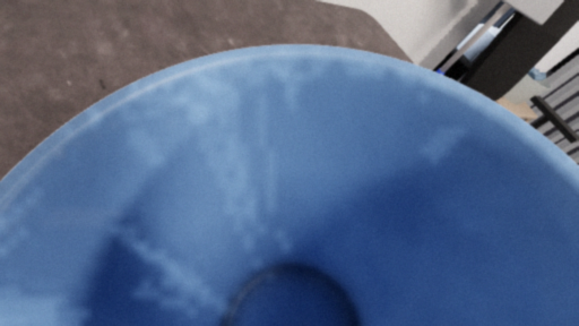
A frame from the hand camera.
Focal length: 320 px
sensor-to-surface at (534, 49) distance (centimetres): 133.1
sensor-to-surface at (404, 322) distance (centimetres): 9.2
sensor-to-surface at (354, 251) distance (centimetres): 10.5
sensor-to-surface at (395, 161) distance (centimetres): 6.6
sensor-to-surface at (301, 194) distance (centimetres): 9.0
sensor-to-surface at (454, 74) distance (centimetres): 155.2
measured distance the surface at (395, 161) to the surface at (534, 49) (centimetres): 167.3
